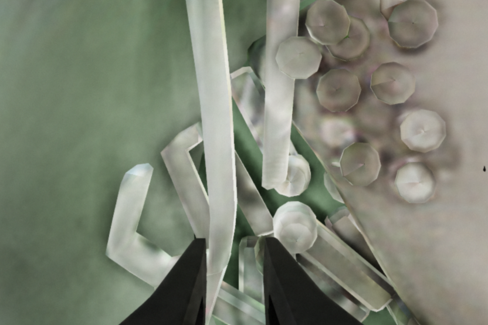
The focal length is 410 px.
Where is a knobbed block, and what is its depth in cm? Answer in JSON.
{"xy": [304, 230], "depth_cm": 12.4}
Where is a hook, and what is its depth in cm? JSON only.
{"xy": [215, 150], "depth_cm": 11.0}
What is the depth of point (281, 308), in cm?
8.1
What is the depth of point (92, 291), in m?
0.12
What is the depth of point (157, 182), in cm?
14.2
